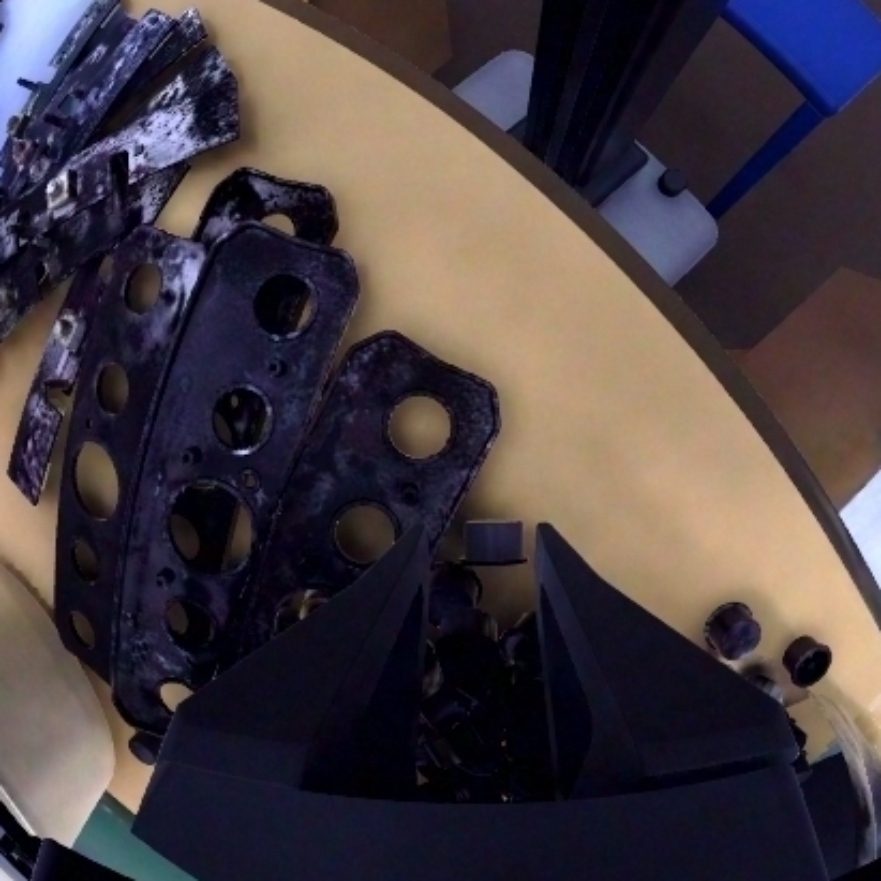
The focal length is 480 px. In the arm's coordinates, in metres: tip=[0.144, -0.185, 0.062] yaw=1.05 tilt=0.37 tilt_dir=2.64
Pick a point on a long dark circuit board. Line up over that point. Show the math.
Long dark circuit board: pixel (13, 296)
Where the gripper would land: (483, 504)
Gap right in the picture ≈ -0.192 m
Gap up in the picture ≈ 0.089 m
Picture right, in the arm's axes = (cos(yaw), sin(yaw)) = (cos(1.05), sin(1.05)) = (0.498, 0.867)
Picture up, in the arm's axes = (-sin(yaw), cos(yaw)) = (-0.867, 0.498)
Move = gap right × picture right + gap up × picture up = -0.192 × (0.498, 0.867) + 0.089 × (-0.867, 0.498) = (-0.173, -0.122) m
Goal = tip + move = (0.144, -0.185) + (-0.173, -0.122) = (-0.029, -0.307) m
Distance to move = √((-0.173)² + (-0.122)²) = 0.212 m
Lined up already (within 0.02 m)? 0.212 ≥ 0.02, so no
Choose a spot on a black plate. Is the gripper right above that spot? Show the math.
Black plate: pixel (189, 391)
Where the gripper would land: (483, 504)
Gap right in the picture ≈ -0.089 m
Gap up in the picture ≈ 0.040 m
Picture right, in the arm's axes = (cos(yaw), sin(yaw)) = (cos(1.05), sin(1.05)) = (0.498, 0.867)
Picture up, in the arm's axes = (-sin(yaw), cos(yaw)) = (-0.867, 0.498)
Move = gap right × picture right + gap up × picture up = -0.089 × (0.498, 0.867) + 0.040 × (-0.867, 0.498) = (-0.079, -0.057) m
Goal = tip + move = (0.144, -0.185) + (-0.079, -0.057) = (0.065, -0.242) m
Distance to move = √((-0.079)² + (-0.057)²) = 0.097 m
Lined up (within 0.02 m)? 0.097 ≥ 0.02, so no
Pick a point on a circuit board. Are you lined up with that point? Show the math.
Circuit board: pixel (88, 168)
Where the gripper would land: (483, 504)
Gap right in the picture ≈ -0.142 m
Gap up in the picture ≈ 0.129 m
Picture right, in the arm's axes = (cos(yaw), sin(yaw)) = (cos(1.05), sin(1.05)) = (0.498, 0.867)
Picture up, in the arm's axes = (-sin(yaw), cos(yaw)) = (-0.867, 0.498)
Move = gap right × picture right + gap up × picture up = -0.142 × (0.498, 0.867) + 0.129 × (-0.867, 0.498) = (-0.183, -0.059) m
Goal = tip + move = (0.144, -0.185) + (-0.183, -0.059) = (-0.039, -0.244) m
Distance to move = √((-0.183)² + (-0.059)²) = 0.192 m
Lined up (within 0.02 m)? 0.192 ≥ 0.02, so no
